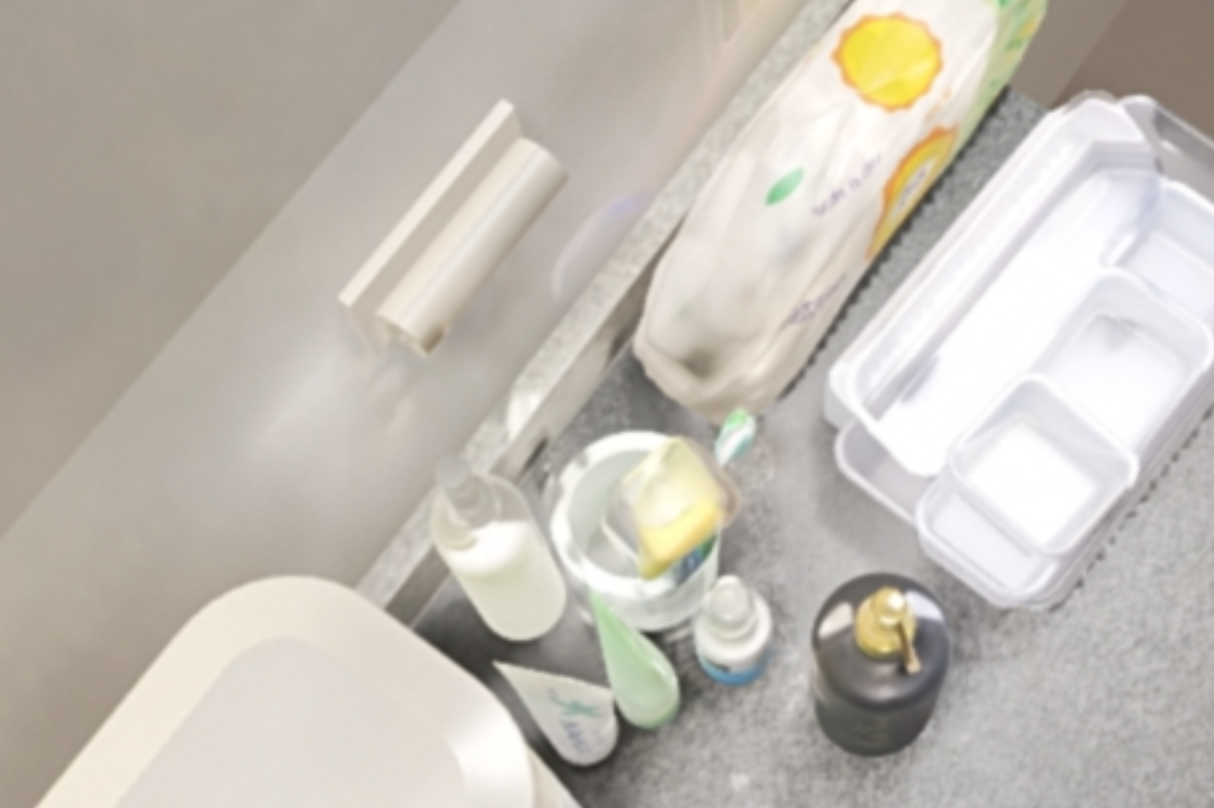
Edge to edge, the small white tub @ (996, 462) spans 8.4cm.
